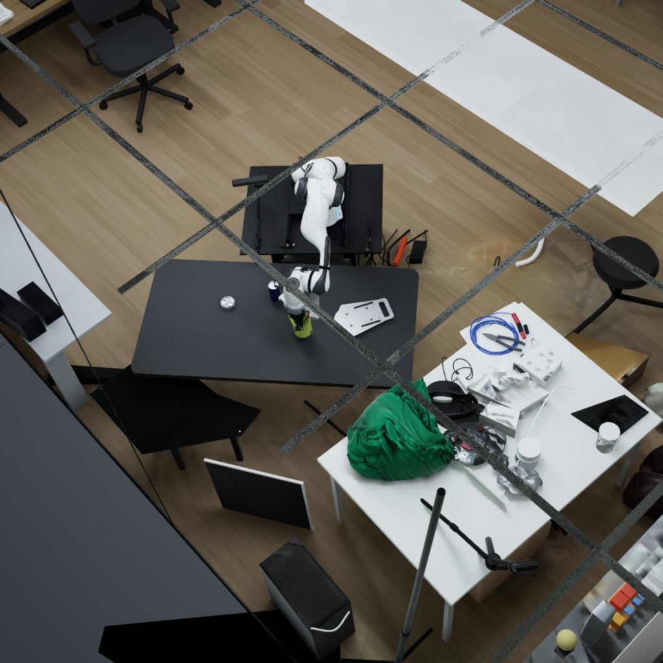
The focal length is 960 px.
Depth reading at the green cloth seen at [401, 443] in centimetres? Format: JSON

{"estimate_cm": 398}

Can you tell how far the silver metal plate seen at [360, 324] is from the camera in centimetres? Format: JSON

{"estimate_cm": 455}

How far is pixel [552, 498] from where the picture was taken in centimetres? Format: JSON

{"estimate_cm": 404}

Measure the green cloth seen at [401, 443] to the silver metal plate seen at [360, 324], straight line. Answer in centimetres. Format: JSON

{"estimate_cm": 78}

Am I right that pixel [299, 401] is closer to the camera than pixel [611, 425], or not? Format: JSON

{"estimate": false}

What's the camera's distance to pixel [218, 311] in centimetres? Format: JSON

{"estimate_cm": 467}

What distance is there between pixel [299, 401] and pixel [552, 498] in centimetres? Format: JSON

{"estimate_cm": 161}

